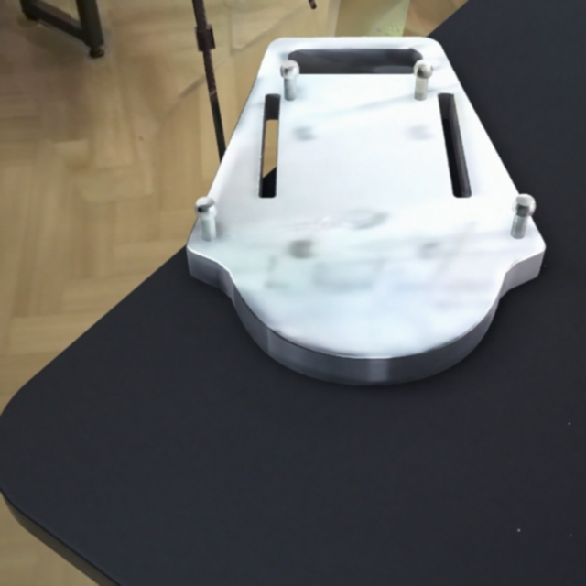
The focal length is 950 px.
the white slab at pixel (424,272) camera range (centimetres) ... 48.2
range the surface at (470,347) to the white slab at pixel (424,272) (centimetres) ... 4.5
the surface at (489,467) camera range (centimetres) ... 42.6
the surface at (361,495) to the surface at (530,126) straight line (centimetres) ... 29.3
